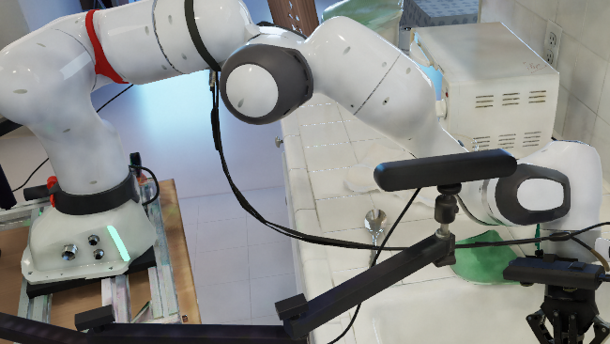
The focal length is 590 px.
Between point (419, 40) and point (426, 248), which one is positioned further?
point (419, 40)

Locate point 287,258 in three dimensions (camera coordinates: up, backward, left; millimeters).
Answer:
(-364, -2451, 70)

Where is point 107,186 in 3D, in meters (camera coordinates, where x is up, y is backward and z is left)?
(-0.025, -0.978, 0.315)

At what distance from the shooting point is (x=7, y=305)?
1042 mm

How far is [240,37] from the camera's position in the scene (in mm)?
817

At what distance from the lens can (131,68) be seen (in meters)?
0.844

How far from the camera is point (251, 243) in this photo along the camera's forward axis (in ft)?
8.403

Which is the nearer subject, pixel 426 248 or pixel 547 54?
pixel 426 248

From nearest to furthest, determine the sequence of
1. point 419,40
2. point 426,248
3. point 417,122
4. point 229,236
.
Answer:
1. point 426,248
2. point 417,122
3. point 419,40
4. point 229,236

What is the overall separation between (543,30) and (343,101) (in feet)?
2.501

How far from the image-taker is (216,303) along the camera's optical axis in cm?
226.1

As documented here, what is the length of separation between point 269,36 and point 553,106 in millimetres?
631

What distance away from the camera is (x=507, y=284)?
2.980ft

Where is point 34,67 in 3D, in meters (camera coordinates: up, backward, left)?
(0.135, -0.814, 0.351)

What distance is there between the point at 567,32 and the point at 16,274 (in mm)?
1195

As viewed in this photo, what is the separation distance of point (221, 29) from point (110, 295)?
0.476 metres

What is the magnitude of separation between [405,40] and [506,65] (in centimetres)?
43.1

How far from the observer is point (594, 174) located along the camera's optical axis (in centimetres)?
80.5

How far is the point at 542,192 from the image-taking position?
2.568 feet

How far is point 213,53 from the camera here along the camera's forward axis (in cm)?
82.1

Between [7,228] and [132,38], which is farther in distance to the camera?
[7,228]

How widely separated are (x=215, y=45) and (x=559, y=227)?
0.544m

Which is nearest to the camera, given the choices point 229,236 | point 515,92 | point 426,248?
point 426,248
